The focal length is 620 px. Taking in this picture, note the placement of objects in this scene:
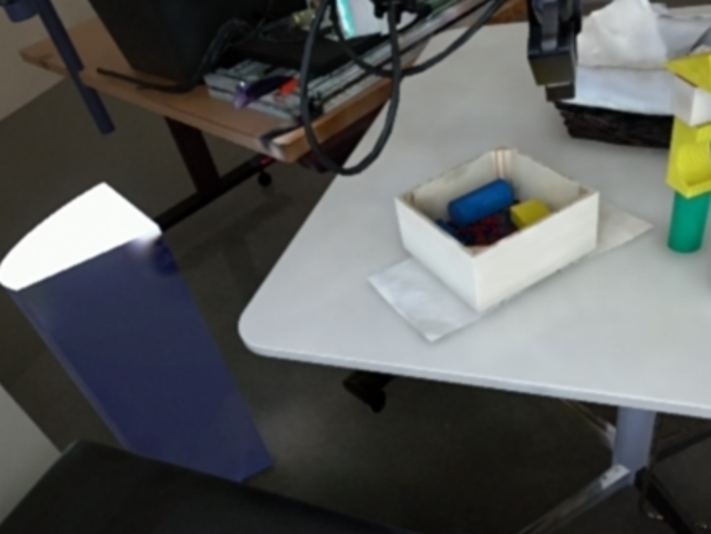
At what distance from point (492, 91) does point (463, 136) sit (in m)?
0.125

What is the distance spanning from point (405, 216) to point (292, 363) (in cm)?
104.8

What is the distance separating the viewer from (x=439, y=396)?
1405mm

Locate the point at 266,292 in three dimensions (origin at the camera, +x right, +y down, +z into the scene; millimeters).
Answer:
(-92, 31, 638)

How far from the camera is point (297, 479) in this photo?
1300 mm

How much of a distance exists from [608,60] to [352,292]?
0.412m

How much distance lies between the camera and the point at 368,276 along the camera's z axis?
623 mm

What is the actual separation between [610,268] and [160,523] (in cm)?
59.4

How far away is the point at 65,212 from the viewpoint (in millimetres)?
1057

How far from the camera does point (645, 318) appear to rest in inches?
19.77

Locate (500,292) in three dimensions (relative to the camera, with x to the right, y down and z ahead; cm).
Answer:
(12.6, 2.7, 54.5)

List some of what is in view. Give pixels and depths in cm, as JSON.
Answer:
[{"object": "open box", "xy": [481, 271], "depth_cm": 52.0}, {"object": "tall dark blue box", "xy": [134, 305], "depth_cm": 100.0}, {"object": "white napkin", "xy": [429, 308], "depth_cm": 56.2}]

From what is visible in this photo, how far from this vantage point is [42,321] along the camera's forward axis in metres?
0.948

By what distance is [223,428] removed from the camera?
1226mm

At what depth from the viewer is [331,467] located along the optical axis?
130.9 centimetres
